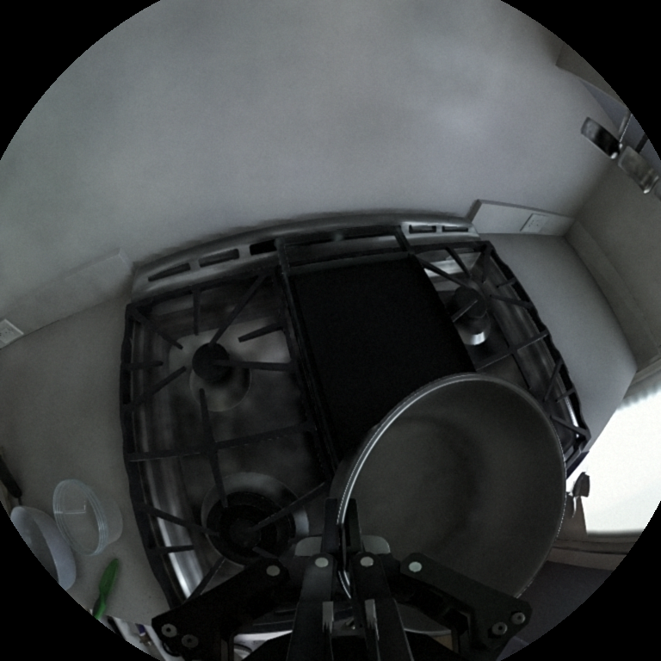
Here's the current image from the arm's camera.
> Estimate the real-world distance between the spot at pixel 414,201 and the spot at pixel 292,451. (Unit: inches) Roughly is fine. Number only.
20
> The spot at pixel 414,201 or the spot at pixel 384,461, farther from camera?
spot at pixel 414,201
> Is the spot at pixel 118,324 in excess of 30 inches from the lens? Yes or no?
no
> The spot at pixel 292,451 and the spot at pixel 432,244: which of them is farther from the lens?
spot at pixel 432,244
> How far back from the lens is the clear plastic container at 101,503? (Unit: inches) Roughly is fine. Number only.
8
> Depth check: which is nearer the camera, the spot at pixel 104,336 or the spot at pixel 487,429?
spot at pixel 487,429
